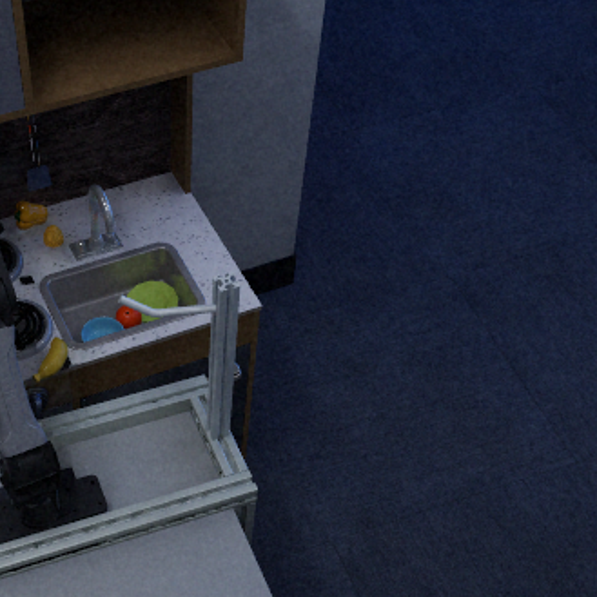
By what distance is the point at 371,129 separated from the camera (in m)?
3.229

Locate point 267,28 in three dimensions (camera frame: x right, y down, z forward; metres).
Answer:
(-0.062, -0.519, 2.192)

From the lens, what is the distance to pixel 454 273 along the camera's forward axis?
287.6cm

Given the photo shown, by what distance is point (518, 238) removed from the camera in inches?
117.31

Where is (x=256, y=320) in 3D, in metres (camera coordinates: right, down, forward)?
(-0.076, 0.040, 2.023)

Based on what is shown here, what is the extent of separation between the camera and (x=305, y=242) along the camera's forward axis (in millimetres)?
2905

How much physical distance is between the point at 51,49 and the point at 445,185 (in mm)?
1587

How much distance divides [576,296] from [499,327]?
235 millimetres

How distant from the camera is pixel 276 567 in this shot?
2.261 meters

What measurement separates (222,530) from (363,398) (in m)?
0.936

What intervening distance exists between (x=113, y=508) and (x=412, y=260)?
1395 mm

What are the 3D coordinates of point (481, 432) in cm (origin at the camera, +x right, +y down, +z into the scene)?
(41.5, 30.6, 254.3)

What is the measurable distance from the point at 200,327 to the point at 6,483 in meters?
0.519

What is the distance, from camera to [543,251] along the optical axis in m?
2.956

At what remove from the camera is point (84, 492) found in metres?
1.668

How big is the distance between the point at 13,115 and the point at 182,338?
0.527 metres

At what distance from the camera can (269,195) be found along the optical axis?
2.535m

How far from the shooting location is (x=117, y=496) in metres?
1.714
